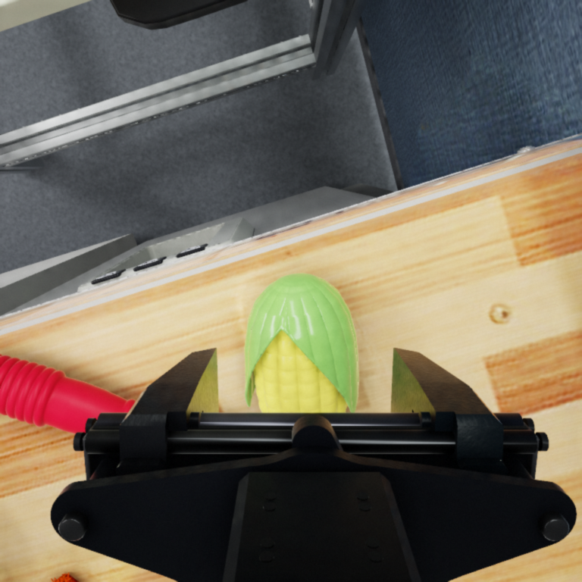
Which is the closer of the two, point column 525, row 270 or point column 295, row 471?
point column 295, row 471
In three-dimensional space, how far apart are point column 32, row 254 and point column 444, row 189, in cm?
roughly 91.7 cm
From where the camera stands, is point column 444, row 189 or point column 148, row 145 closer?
point column 444, row 189
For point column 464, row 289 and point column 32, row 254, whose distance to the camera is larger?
point column 32, row 254
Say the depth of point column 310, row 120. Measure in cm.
roughly 90.9 cm
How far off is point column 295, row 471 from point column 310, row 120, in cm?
roughly 86.9 cm
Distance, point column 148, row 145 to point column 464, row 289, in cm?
roughly 80.8 cm
